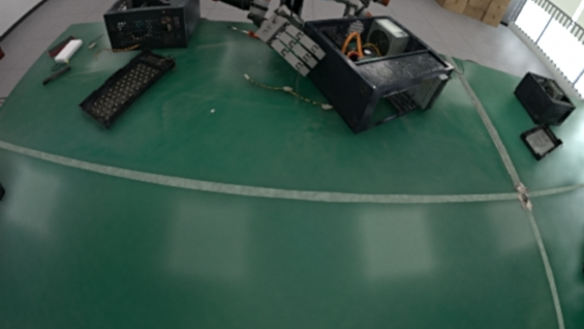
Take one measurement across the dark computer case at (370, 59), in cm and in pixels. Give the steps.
True size ≈ 43.7 cm
Opposite edges: (337, 18), (413, 111)
Size in the image = sqrt((413 - 337)^2 + (111 - 18)^2) = 120 px
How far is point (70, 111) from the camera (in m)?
0.603
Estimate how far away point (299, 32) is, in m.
0.766
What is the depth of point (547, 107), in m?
1.055
